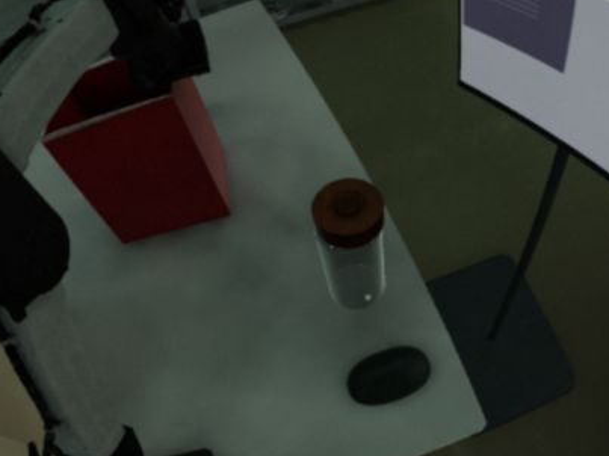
The true width of the brown wooden jar lid at pixel <351, 207> is 8 cm.
